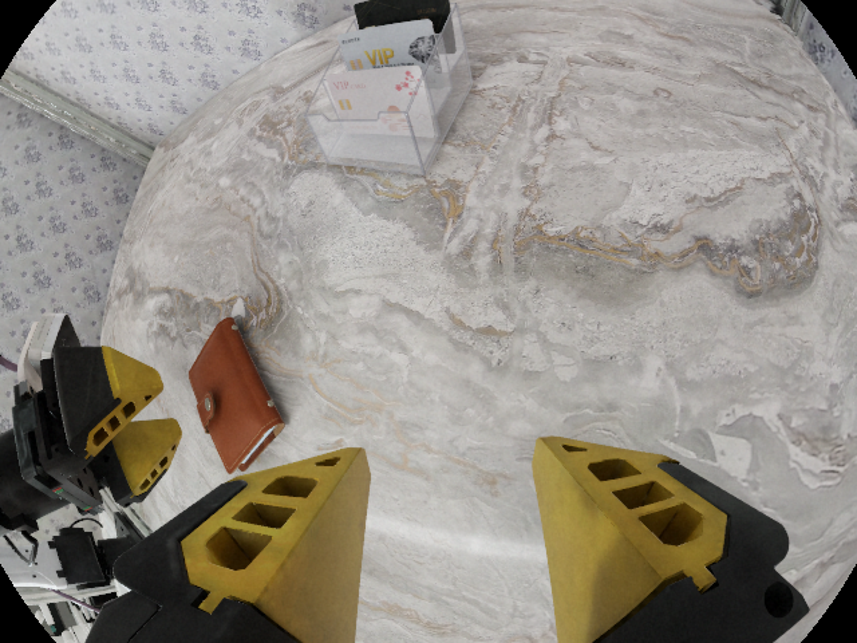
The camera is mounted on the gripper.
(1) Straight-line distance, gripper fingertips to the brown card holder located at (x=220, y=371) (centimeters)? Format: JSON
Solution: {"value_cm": 21.7}
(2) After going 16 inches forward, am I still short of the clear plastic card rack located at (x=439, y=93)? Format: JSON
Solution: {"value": false}
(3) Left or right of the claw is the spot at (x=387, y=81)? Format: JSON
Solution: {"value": "left"}
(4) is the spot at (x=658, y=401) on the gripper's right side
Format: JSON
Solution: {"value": true}
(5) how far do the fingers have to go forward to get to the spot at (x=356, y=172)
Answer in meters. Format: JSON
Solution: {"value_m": 0.195}
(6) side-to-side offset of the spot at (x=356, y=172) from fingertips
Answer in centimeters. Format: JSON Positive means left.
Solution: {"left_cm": 6.5}
